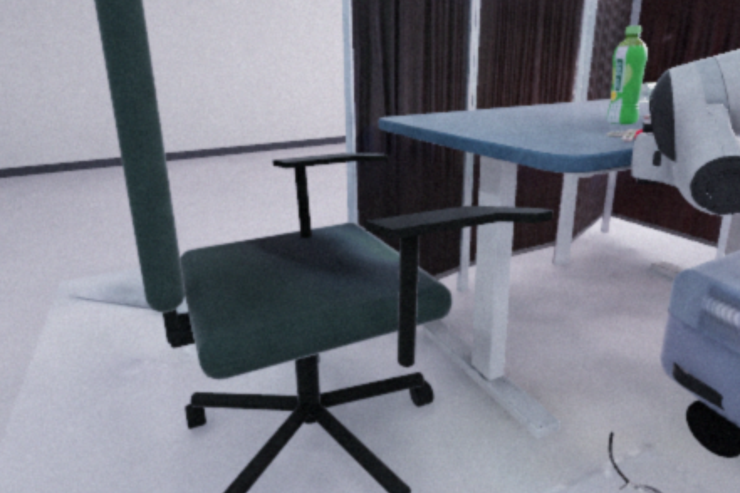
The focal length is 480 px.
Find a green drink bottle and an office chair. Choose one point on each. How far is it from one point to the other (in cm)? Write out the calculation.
Green drink bottle: pixel (630, 62), depth ≈ 104.0 cm
Office chair: pixel (240, 332), depth ≈ 75.3 cm
Difference in the image plane ≈ 93.5 cm
Depth difference = 104.0 - 75.3 = 28.7 cm
Straight-line distance = sqrt(difference in the image plane^2 + depth difference^2) = sqrt(93.5^2 + 28.7^2) = 97.8 cm
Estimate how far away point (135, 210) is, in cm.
64.3
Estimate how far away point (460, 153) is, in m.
1.671
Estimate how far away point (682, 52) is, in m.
1.952
